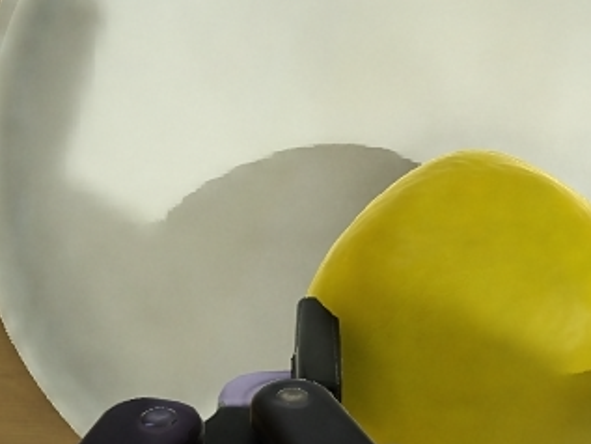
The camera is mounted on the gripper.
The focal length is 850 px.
**I want to know how far the spot at pixel 368,88 is from the camera.
a: 375 millimeters b: 200 millimeters c: 106 millimeters**
b

**How much distance lies between the spot at pixel 368,88 and the spot at pixel 364,55, point to point (mm)?**
8 millimeters

**How much more distant from the viewpoint is the spot at pixel 364,55 than the spot at pixel 504,375?
a: 37 millimeters b: 56 millimeters c: 24 millimeters d: 85 millimeters**
b

